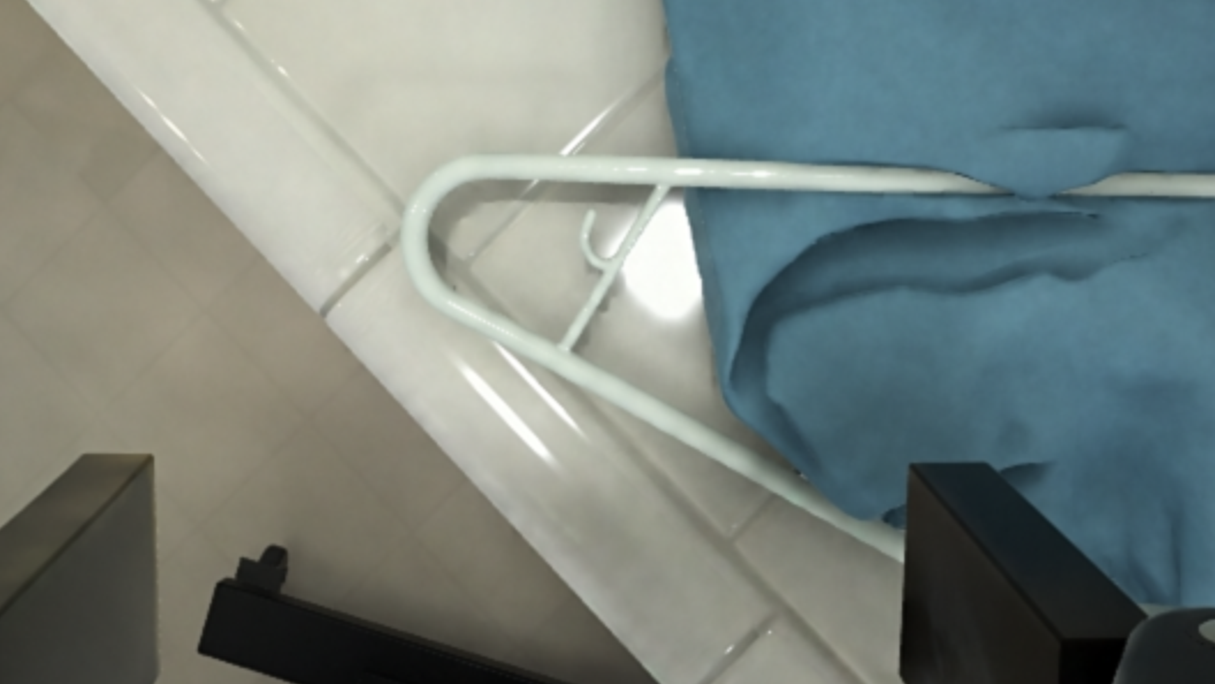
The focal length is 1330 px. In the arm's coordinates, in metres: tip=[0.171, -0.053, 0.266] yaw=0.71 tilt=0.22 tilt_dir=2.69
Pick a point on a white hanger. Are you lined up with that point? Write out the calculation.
White hanger: pixel (567, 360)
Spot straight below the gripper: (610, 395)
Error right in the picture ≈ -0.011 m
Error up in the picture ≈ 0.010 m
Picture right, in the arm's axes = (cos(yaw), sin(yaw)) = (cos(0.71), sin(0.71)) = (0.758, 0.652)
Picture up, in the arm's axes = (-sin(yaw), cos(yaw)) = (-0.652, 0.758)
Move = error right × picture right + error up × picture up = -0.011 × (0.758, 0.652) + 0.010 × (-0.652, 0.758) = (-0.015, 0.000) m
New position = tip + move = (0.171, -0.053) + (-0.015, 0.000) = (0.156, -0.053) m
Distance to move = √((-0.015)² + 0.000²) = 0.015 m
Lined up (within 0.02 m)? 0.015 < 0.02, so yes
